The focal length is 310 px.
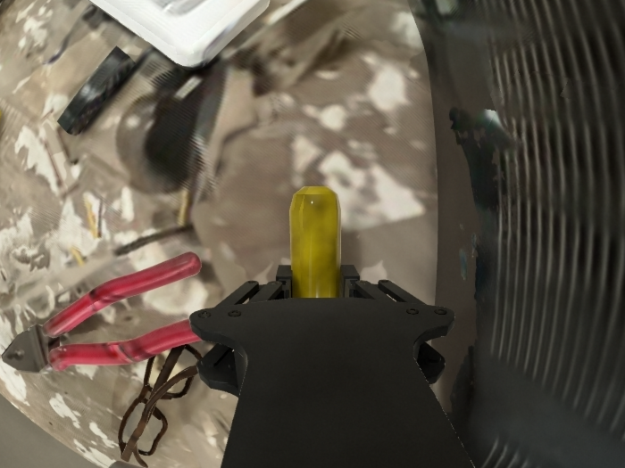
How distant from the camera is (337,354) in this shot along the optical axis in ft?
0.249

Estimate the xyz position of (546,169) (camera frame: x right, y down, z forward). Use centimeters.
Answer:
(9.2, -2.5, 9.5)

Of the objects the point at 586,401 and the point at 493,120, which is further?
the point at 493,120

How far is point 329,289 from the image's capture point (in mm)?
151

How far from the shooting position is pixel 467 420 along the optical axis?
0.142m

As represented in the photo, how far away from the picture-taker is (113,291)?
0.164 m

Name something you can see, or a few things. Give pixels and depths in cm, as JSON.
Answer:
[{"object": "brown eyeglasses", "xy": [167, 371], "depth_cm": 16.6}, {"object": "red handled pliers", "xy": [23, 351], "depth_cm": 15.2}, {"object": "small black block", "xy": [105, 85], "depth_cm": 15.2}, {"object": "yellow screwdriver", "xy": [321, 244], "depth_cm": 14.7}]

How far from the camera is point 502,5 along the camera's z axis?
0.322ft

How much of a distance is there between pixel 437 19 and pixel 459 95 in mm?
57

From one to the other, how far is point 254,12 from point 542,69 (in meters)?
0.166

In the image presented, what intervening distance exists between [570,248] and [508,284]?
47 millimetres

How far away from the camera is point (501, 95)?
0.120 metres

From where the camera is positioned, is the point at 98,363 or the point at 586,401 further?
the point at 98,363

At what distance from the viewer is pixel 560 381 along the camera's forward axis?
0.273 feet

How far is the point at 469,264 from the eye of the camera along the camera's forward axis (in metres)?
0.162

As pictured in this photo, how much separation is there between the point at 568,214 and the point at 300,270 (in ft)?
0.398

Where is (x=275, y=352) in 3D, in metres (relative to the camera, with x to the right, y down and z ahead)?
(-0.009, 0.031, 0.076)

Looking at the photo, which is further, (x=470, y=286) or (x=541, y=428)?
(x=470, y=286)
